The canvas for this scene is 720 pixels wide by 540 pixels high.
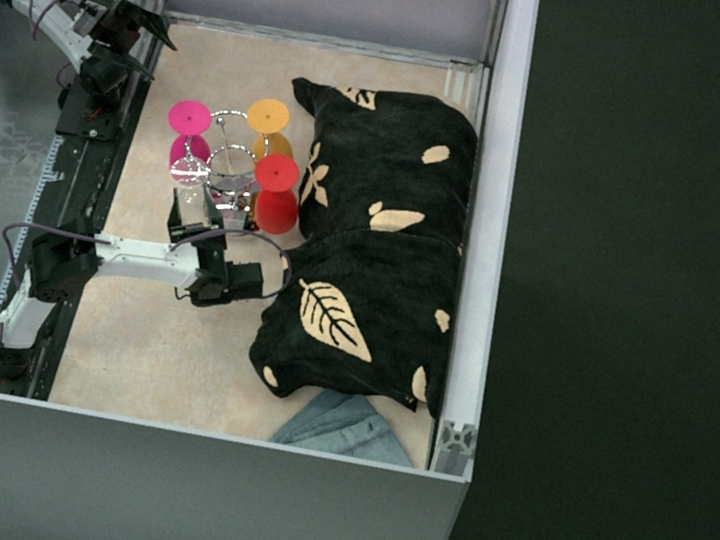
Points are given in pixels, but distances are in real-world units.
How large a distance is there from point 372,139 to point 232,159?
0.35 meters

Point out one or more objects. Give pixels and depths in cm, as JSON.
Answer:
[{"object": "black patterned cloth", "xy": [378, 210], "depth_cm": 196.8}, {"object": "red wine glass", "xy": [282, 212], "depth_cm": 202.2}]

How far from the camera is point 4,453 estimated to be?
1218mm

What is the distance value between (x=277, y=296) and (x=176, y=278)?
0.952ft

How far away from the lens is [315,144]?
6.920ft

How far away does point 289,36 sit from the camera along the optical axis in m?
2.41

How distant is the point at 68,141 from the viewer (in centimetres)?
225.0

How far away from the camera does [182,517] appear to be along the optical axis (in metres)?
1.35

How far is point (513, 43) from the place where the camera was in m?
1.65

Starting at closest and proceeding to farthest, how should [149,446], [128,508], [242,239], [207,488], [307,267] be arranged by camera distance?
1. [149,446]
2. [207,488]
3. [128,508]
4. [307,267]
5. [242,239]

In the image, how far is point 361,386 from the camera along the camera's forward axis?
1.98 meters

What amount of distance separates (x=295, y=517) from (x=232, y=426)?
2.481 ft

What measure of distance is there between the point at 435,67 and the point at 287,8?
35.3 centimetres

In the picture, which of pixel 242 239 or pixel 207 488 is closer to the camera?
pixel 207 488

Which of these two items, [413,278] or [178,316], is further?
[178,316]

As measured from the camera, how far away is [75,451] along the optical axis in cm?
115.5

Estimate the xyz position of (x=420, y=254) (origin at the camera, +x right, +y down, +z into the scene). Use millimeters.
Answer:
(108, -28, 1943)

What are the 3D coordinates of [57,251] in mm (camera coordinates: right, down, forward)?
(-471, -28, 1699)
